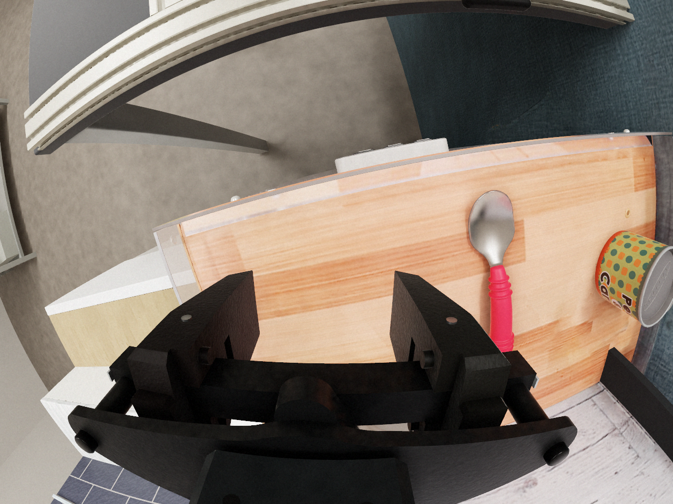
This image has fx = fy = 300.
depth reading for the can near (x=642, y=277):
14cm.
less depth (point (x=603, y=116) vs the spoon near (x=496, y=237)):
The spoon near (x=496, y=237).
point (x=187, y=13) depth estimate:
14cm.
point (x=327, y=157) range from camera:
102cm.
closer: point (x=90, y=296) or point (x=601, y=74):
Point (x=601, y=74).
point (x=124, y=95) depth (from camera):
17cm.
measured distance the spoon near (x=496, y=237) to the can near (x=642, y=277):
13cm.
point (x=402, y=97) observed depth:
96cm.
